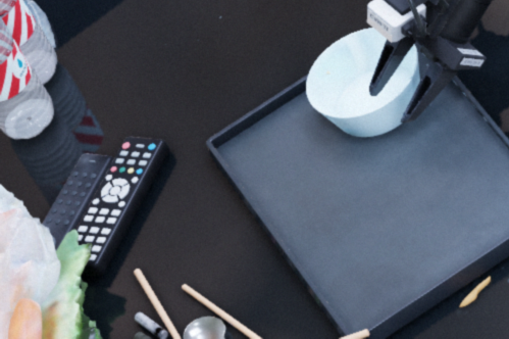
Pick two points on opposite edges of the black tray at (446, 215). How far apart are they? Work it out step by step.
Physical size ≈ 24.4 cm
Opposite edges: (282, 254), (483, 108)
Apparent size = √((483 - 282)² + (254 - 108)²) = 248 px
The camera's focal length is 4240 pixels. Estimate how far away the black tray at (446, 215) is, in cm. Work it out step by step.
Depth = focal length × physical size / apparent size = 4240 × 24.4 / 248 = 417.2 cm
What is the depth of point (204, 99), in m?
4.277
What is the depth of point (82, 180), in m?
4.234
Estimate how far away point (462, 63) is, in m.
4.045
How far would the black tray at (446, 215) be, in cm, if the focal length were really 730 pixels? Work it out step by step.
Depth = focal length × physical size / apparent size = 730 × 24.4 / 248 = 71.8 cm
